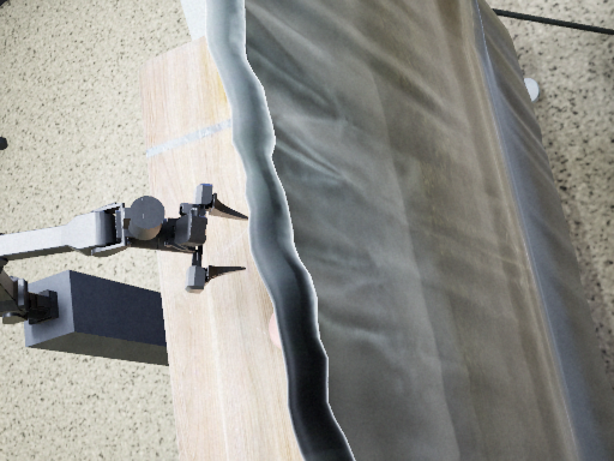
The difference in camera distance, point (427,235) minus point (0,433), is -201cm.
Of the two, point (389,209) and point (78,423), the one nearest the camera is point (389,209).
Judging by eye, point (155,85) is 195cm from the camera.
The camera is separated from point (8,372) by 314cm.
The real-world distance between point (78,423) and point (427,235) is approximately 216cm.
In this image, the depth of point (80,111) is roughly 325cm.
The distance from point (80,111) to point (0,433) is 117cm.
